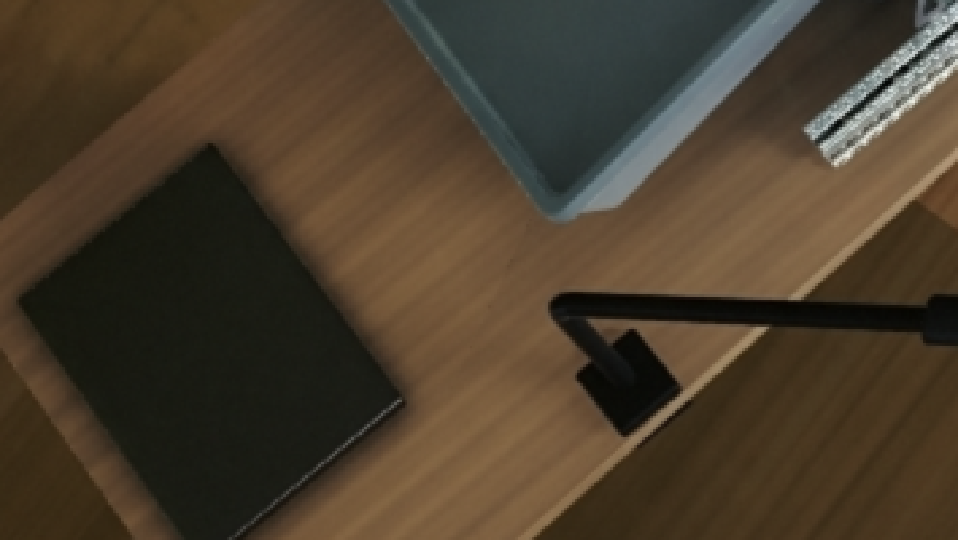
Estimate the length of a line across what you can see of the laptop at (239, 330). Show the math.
Real span ~ 24.0 cm
Endpoints: (105, 431), (312, 277)
Span in pixels = sqrt((312 - 105)**2 + (431 - 277)**2) = 258 px
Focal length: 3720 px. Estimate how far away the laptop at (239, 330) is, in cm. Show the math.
Distance = focal length * real span / span in pixels = 3720 * 24.0 / 258 = 346.0 cm
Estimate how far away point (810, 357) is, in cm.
415.5
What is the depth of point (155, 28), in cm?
454.3
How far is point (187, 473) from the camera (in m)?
3.429
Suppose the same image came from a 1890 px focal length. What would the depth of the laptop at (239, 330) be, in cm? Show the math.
Distance = focal length * real span / span in pixels = 1890 * 24.0 / 258 = 175.8 cm
